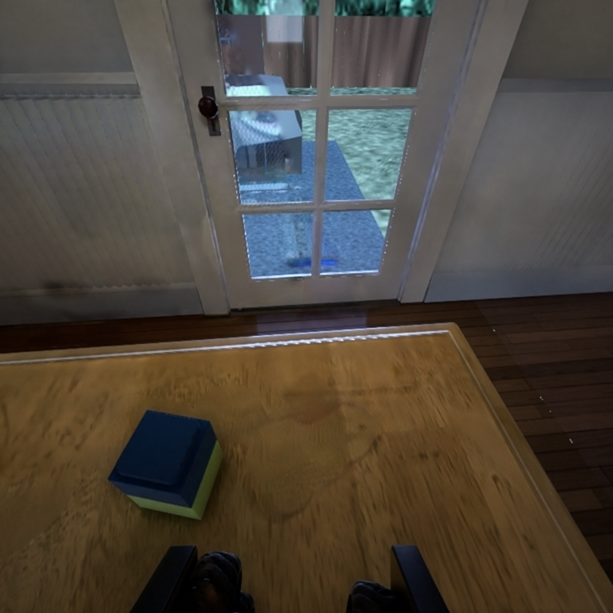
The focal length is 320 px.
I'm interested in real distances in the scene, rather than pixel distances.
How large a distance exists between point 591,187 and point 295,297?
127.9 centimetres

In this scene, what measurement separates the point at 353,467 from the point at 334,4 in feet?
3.654

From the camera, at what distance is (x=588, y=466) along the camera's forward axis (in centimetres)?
104.8

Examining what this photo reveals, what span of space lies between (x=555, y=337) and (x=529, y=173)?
0.735 metres

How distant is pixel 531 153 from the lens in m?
1.164

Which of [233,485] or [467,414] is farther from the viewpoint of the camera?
[467,414]

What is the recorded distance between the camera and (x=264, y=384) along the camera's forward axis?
0.212 meters

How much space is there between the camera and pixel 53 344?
55.61 inches

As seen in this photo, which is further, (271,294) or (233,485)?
(271,294)

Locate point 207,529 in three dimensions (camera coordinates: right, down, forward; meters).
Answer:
(-0.047, 0.106, 0.154)

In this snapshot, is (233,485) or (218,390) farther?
(218,390)

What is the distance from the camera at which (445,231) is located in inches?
52.76

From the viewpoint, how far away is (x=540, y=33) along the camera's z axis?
3.054 feet

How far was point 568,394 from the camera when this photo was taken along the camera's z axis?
4.069 feet

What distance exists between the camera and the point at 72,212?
1155 millimetres

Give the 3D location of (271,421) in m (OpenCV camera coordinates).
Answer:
(-0.021, 0.069, 0.193)

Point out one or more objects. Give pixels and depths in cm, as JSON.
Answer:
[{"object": "blue block", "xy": [153, 464], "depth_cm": 13.3}]

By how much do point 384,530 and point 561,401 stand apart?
1.431 meters
